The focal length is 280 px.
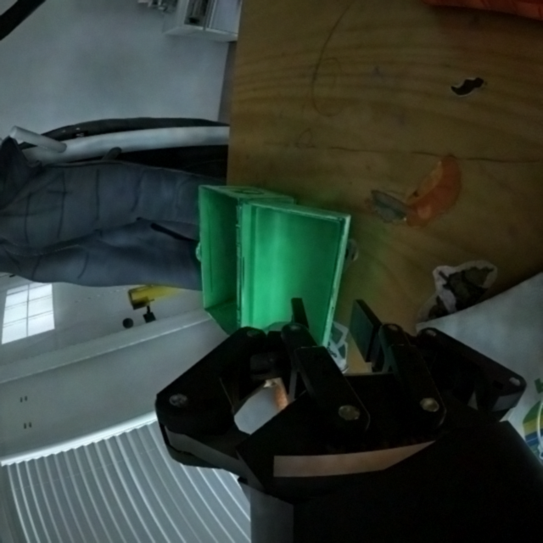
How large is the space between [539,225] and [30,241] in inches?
21.27

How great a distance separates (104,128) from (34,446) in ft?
4.36

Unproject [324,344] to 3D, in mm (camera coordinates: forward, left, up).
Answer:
(207, -40, -55)

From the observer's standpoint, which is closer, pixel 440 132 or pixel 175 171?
pixel 440 132

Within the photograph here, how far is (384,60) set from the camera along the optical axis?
135mm

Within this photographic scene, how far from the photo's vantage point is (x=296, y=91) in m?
0.20

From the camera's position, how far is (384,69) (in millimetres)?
138

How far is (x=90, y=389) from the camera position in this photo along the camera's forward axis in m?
1.10

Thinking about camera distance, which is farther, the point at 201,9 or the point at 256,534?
the point at 201,9

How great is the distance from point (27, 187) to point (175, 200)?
9.75 inches

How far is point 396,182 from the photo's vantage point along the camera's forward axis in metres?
0.16

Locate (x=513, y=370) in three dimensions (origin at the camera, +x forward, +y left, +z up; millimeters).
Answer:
(106, -132, -54)

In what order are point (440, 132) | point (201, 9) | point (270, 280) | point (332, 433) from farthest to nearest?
1. point (201, 9)
2. point (270, 280)
3. point (440, 132)
4. point (332, 433)

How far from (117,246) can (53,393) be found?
1.17m

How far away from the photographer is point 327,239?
0.700 ft

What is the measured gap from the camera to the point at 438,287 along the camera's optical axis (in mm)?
152

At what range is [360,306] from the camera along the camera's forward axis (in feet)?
0.49
